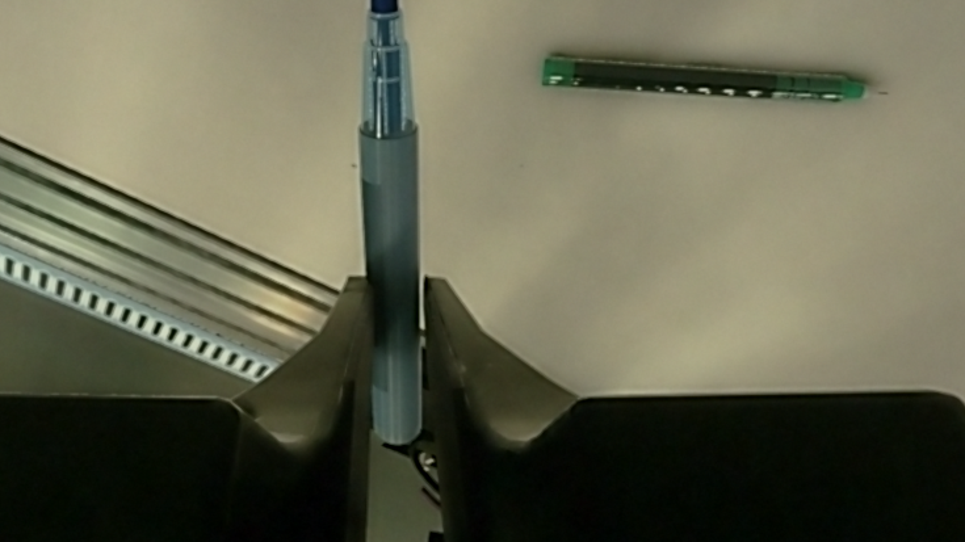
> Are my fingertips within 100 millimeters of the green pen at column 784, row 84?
no
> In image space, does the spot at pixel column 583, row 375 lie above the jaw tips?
no
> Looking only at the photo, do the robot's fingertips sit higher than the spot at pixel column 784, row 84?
no
